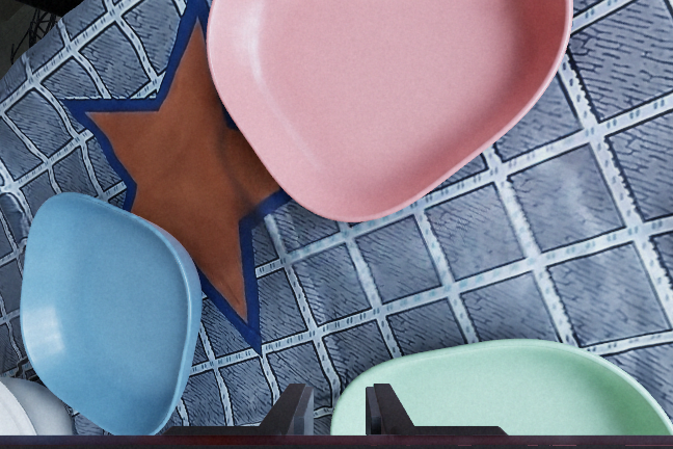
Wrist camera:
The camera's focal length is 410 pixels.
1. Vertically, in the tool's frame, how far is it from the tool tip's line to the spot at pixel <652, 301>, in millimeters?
up: 45 mm
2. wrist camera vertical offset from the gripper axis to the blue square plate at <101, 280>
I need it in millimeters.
up: 54 mm
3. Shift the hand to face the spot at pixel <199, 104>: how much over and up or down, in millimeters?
left: 85 mm, then up: 158 mm
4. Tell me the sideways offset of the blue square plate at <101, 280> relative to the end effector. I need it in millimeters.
left: 170 mm
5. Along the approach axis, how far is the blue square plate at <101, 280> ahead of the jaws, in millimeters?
128 mm
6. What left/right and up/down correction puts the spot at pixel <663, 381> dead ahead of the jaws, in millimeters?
right: 133 mm, then up: 12 mm
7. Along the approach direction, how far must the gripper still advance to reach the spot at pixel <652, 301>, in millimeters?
5 mm
